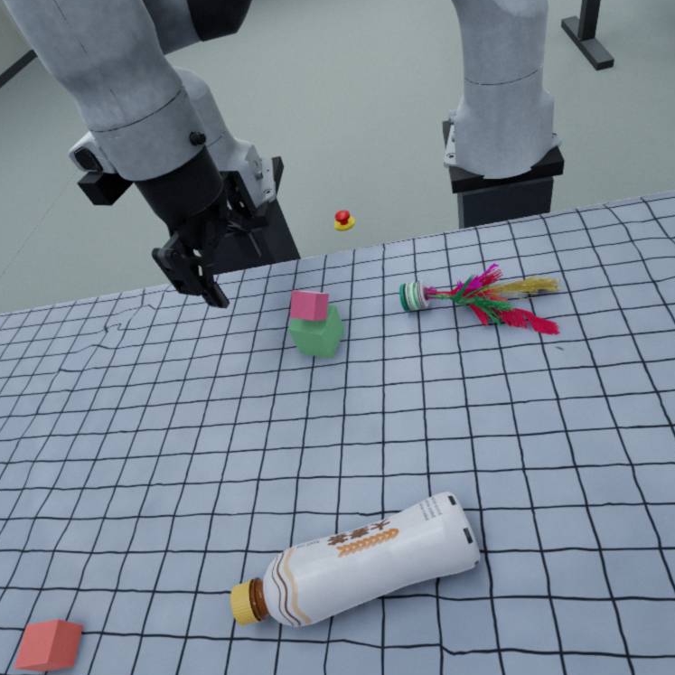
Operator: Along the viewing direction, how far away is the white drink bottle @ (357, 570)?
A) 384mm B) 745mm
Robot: A)
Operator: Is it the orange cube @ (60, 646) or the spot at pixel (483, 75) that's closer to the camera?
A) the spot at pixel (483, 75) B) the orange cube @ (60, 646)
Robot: B)
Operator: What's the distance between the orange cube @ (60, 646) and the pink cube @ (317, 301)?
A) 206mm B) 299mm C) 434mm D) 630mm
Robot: C)
